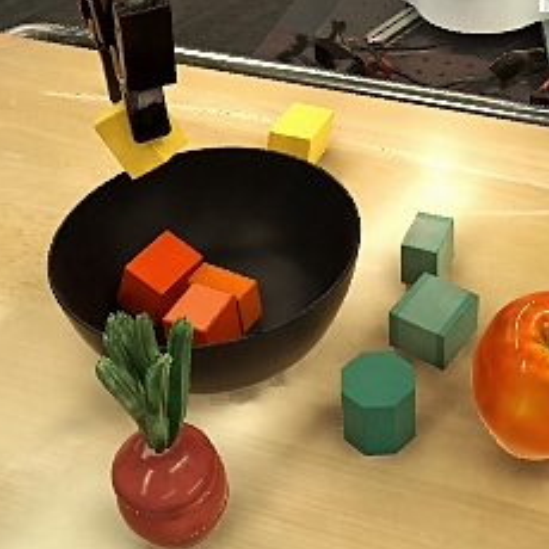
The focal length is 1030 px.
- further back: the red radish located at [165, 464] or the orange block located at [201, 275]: orange block
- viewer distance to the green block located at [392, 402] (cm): 50.9
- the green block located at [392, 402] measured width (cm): 3.6
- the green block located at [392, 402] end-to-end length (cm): 5.2
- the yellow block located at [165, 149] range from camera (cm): 59.4
